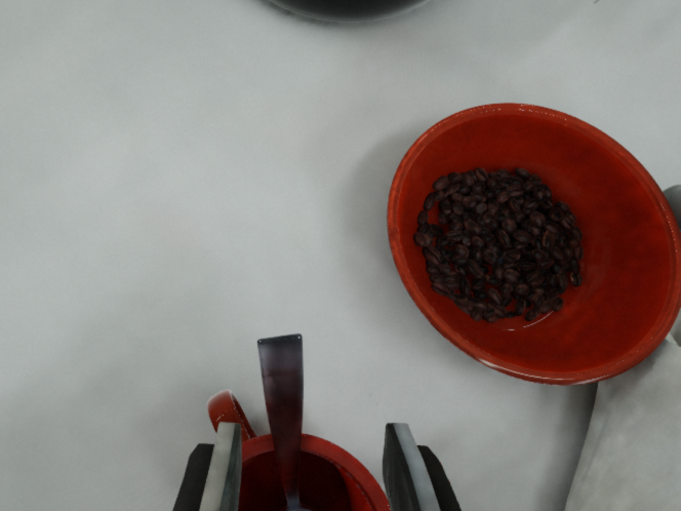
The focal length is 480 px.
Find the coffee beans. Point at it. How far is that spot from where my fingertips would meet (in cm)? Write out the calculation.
Where the fingertips would meet: at (312, 439), depth ≈ 15.2 cm
Coffee beans: at (535, 275), depth ≈ 29.8 cm
Forward = object depth − fingertip depth = 29.8 − 15.2 = 14.6 cm
Right of the fingertips ≈ 14.7 cm
Down from the fingertips ≈ -3.5 cm
Total distance = √(forward² + right² + down²) = √(14.6² + 14.7² + (-3.5)²) = 21.0 cm
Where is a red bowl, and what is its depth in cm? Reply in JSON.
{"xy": [638, 228], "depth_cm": 28.2}
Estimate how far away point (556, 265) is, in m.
0.299
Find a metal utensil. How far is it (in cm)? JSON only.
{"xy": [276, 358], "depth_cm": 16.5}
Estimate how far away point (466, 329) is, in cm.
28.2
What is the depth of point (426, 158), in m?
0.293
